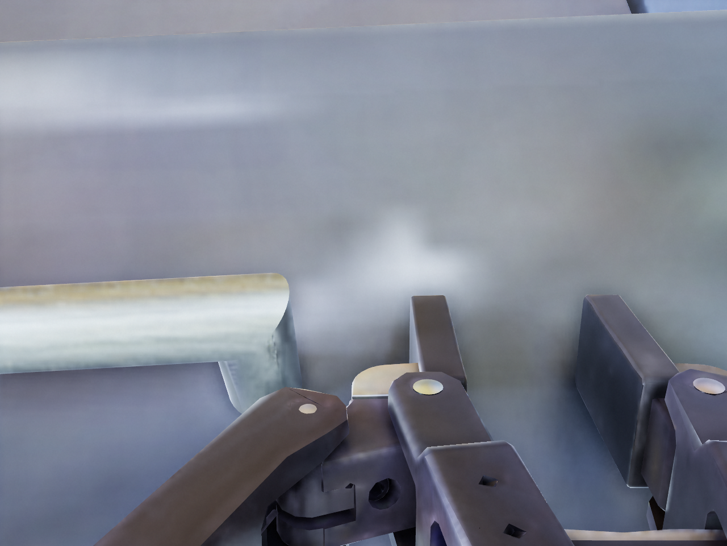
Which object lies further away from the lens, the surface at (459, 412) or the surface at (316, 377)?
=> the surface at (316, 377)
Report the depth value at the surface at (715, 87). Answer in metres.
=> ~0.222 meters
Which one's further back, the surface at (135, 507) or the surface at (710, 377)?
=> the surface at (135, 507)
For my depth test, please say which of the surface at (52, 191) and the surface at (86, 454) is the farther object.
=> the surface at (52, 191)
